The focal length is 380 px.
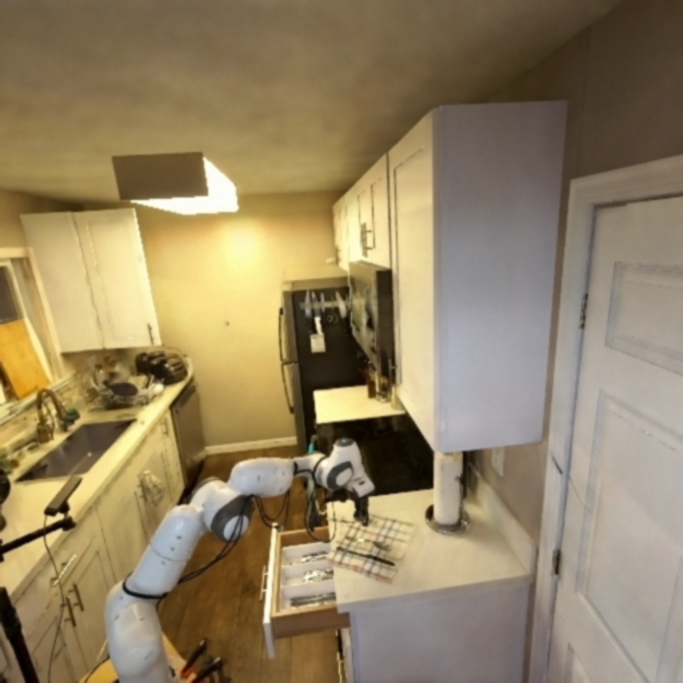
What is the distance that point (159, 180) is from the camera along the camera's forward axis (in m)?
1.712

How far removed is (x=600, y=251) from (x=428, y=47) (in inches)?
24.33

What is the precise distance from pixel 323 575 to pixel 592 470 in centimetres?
105.9

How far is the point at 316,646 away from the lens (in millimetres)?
1972

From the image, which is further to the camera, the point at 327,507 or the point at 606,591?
the point at 327,507

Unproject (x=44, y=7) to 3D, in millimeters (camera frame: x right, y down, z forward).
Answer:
(-507, -571, 653)

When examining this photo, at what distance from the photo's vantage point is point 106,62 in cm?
85.3

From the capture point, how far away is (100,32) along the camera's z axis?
0.739 m

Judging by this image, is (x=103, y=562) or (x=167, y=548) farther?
(x=103, y=562)

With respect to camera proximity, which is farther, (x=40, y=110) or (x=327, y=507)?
(x=327, y=507)

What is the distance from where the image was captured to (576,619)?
3.480ft

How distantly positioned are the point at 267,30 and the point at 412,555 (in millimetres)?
1564

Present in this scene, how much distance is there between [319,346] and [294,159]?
1347 millimetres

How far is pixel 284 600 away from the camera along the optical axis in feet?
4.615

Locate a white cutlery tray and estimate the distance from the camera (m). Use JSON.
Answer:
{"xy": [294, 572], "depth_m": 1.504}

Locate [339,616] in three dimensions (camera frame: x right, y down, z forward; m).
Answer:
(-0.007, 0.934, 1.296)

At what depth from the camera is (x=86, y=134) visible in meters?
1.346

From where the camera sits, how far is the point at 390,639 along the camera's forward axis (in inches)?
51.09

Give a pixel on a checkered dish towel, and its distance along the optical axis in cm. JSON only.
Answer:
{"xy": [394, 535], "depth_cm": 145.4}
